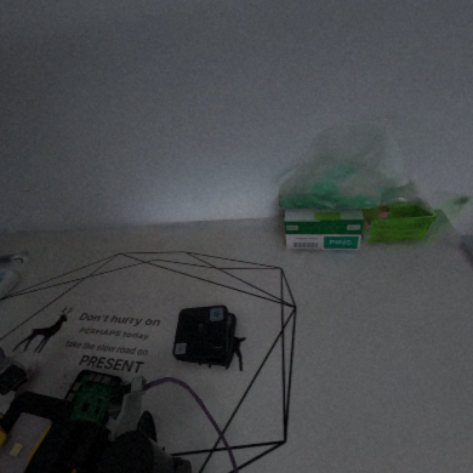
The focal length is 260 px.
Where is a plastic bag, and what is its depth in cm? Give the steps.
Location: (331, 163)
Edge pixels: (341, 123), (343, 208)
Span in the image = √((343 - 341)² + (208 - 123)²) = 85 px
Actual span ≈ 19.7 cm
Distance = focal length · actual span / span in the image = 260 · 19.7 / 85 = 60.3 cm
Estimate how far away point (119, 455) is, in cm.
25.0
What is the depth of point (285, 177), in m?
0.704
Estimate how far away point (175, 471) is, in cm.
27.7
